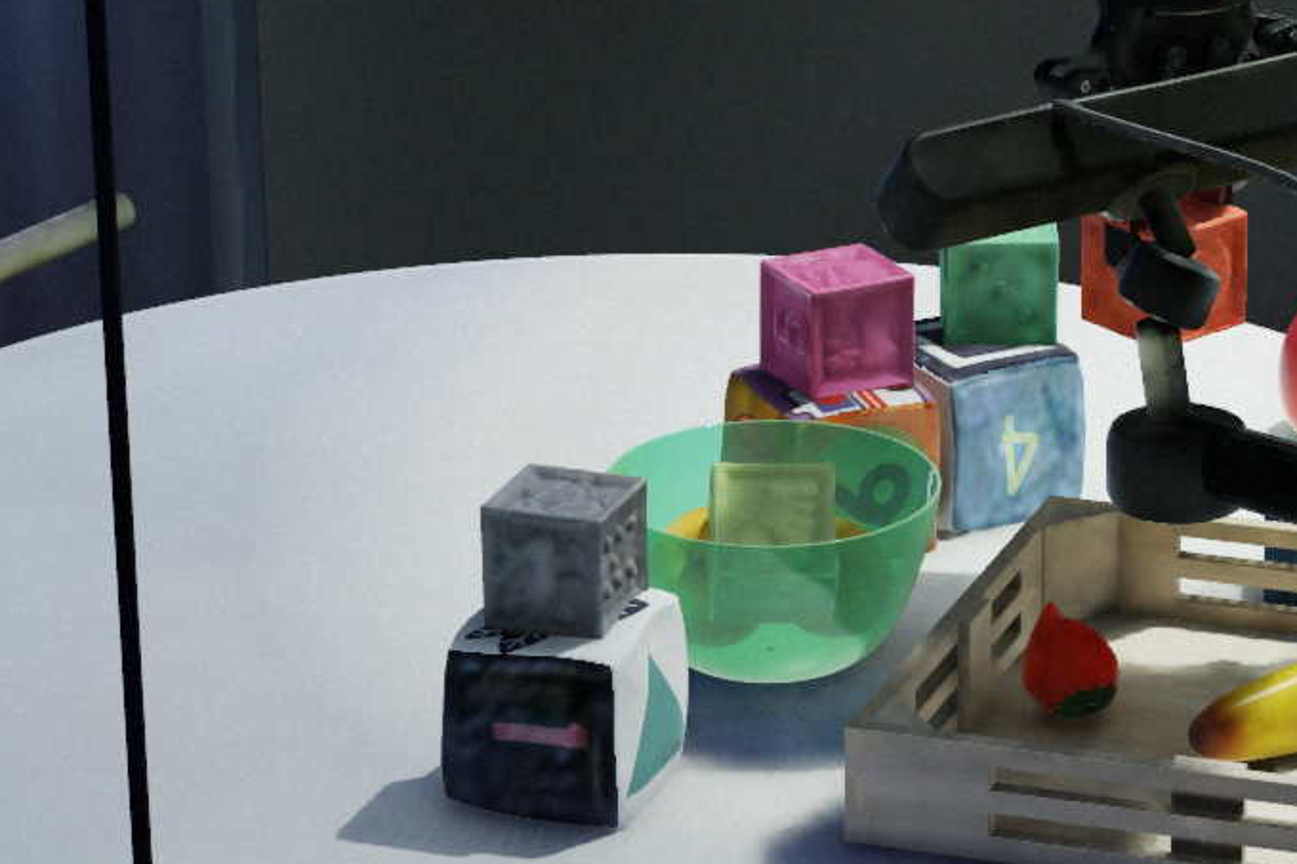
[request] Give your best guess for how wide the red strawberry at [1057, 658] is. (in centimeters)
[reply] 4 cm
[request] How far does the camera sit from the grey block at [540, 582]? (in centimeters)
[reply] 231 cm
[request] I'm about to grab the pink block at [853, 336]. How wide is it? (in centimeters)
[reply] 7 cm
